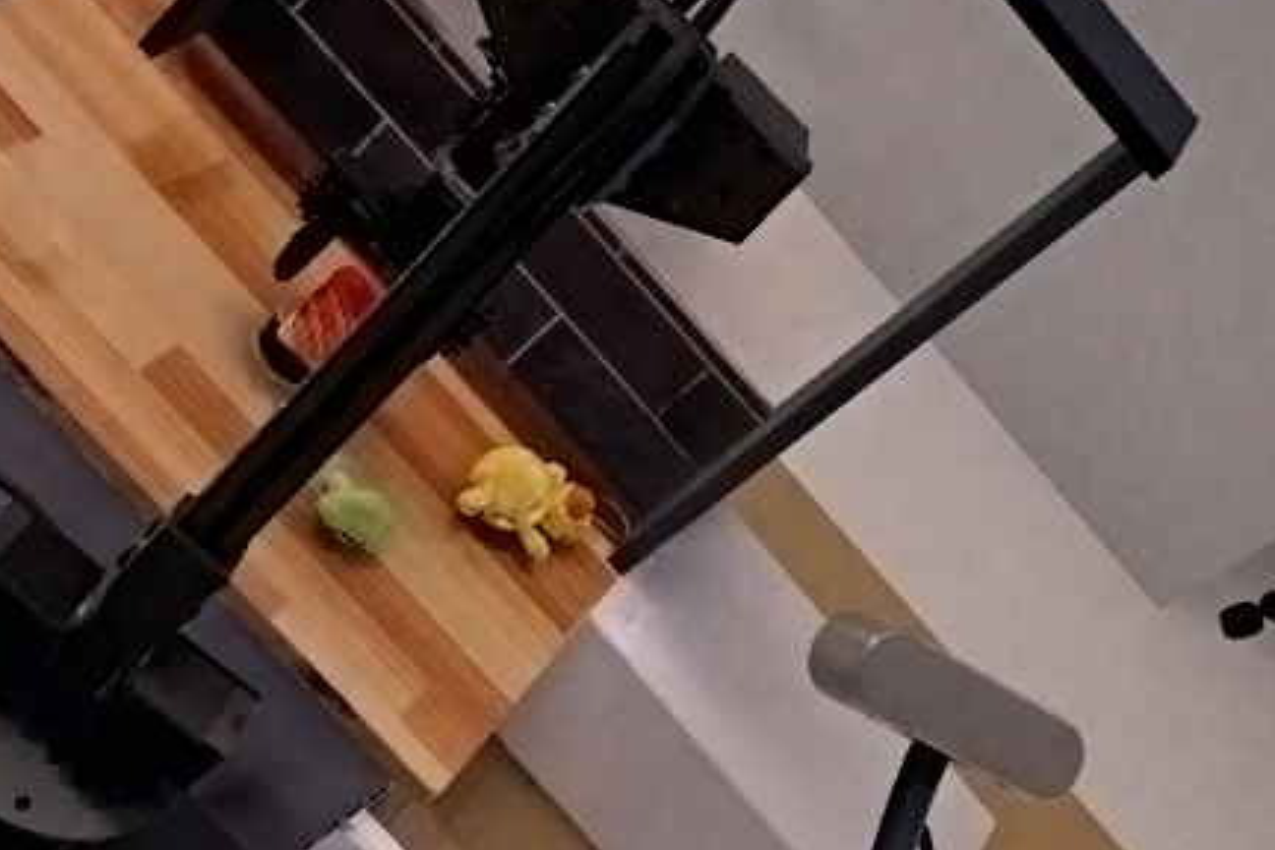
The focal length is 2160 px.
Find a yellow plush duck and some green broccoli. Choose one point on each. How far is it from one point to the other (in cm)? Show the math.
Yellow plush duck: at (497, 497), depth ≈ 102.5 cm
Green broccoli: at (352, 512), depth ≈ 95.6 cm
Difference across the image ≈ 5.8 cm
Depth difference = 102.5 − 95.6 = 6.9 cm
Straight-line distance = √(difference across the image² + depth difference²) = √(5.8² + 6.9²) = 9.0 cm
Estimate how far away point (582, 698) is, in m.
1.127
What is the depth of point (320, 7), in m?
1.048
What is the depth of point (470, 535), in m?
1.039
